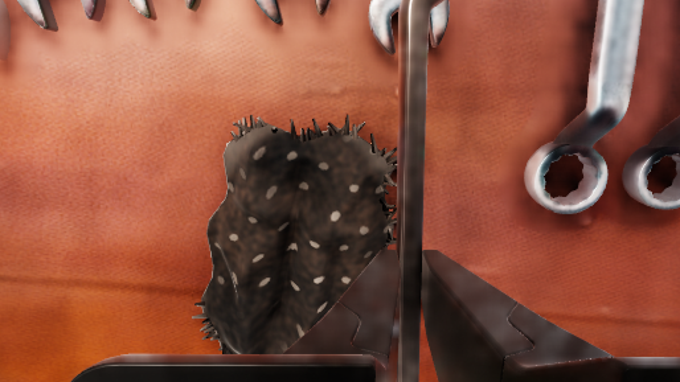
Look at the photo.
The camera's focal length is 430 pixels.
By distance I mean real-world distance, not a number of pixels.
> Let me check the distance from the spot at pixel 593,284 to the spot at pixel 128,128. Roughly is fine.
0.19 m.
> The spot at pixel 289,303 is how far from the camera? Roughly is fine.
0.17 m.
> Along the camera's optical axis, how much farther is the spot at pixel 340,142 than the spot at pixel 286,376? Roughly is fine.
0.12 m.
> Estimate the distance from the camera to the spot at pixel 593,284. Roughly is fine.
0.17 m.
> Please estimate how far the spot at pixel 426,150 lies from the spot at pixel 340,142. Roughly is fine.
0.03 m.
